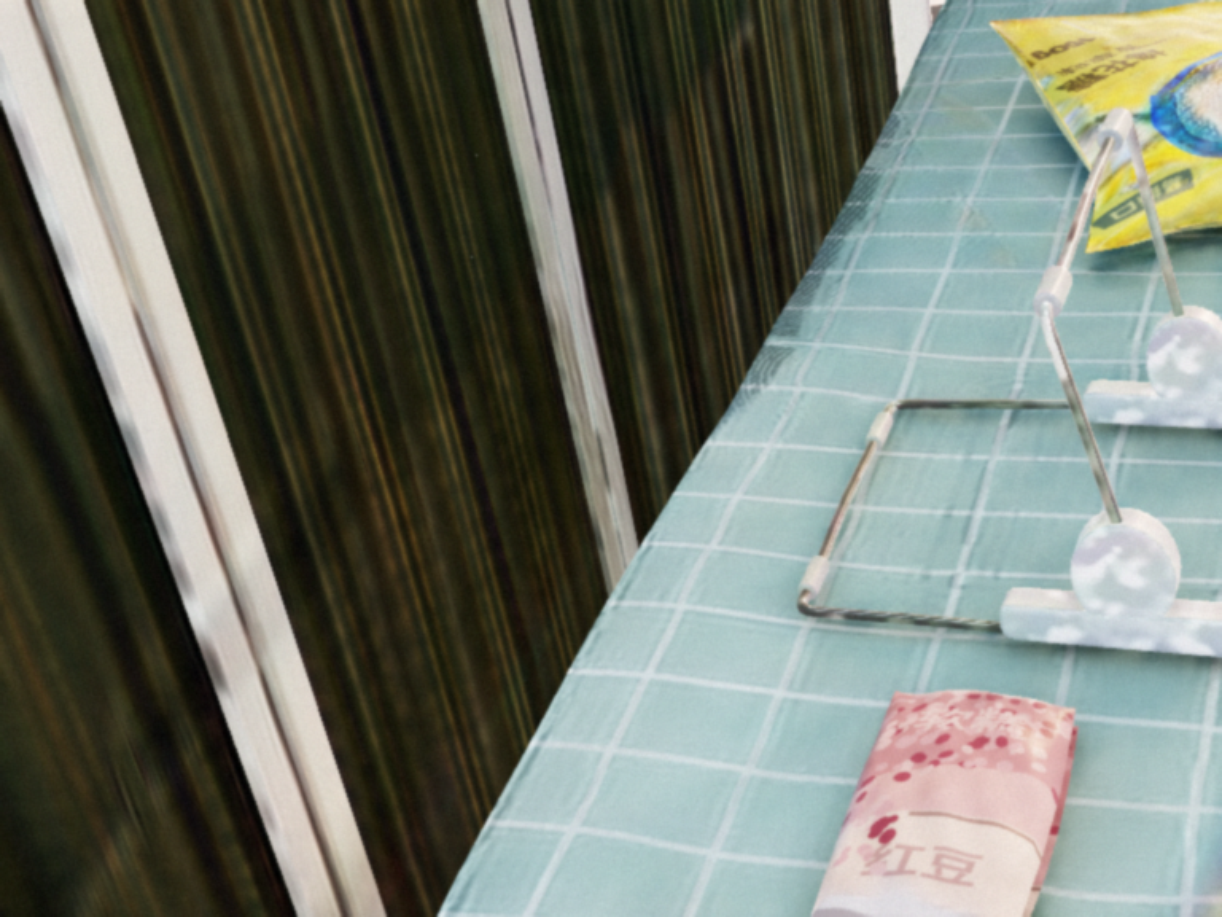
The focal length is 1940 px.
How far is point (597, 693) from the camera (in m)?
0.678
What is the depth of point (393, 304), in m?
1.055
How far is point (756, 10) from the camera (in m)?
1.535
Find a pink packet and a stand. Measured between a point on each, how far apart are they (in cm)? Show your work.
Pink packet: pixel (988, 798), depth ≈ 57.7 cm
Stand: pixel (1125, 593), depth ≈ 63.8 cm
Gap across the image ≈ 8.0 cm
Depth gap = 63.8 - 57.7 = 6.1 cm
Total distance = √(gap across the image² + depth gap²) = √(8.0² + 6.1²) = 10.1 cm
